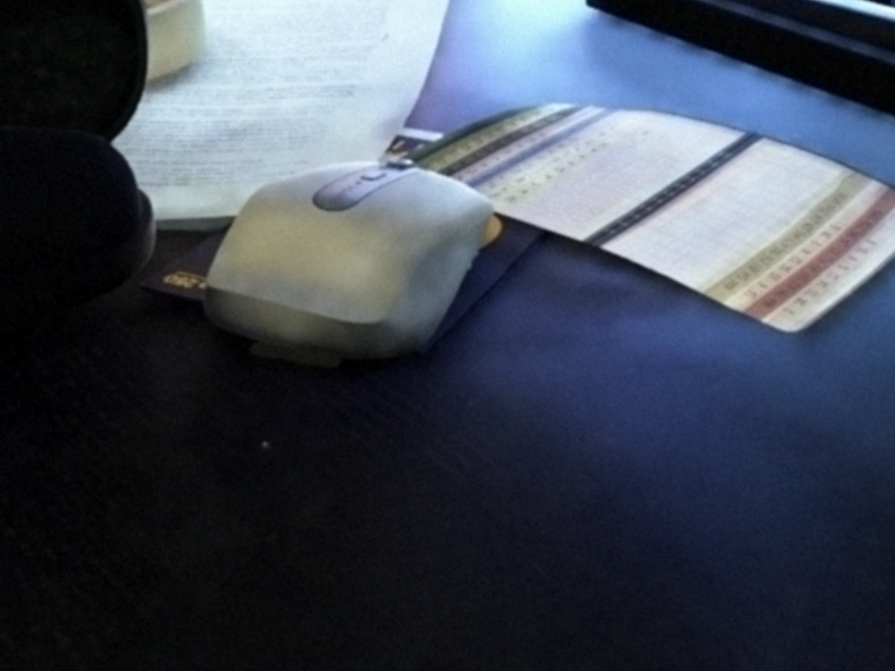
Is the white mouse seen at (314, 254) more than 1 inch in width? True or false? True.
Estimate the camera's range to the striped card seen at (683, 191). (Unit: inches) About 17 inches.
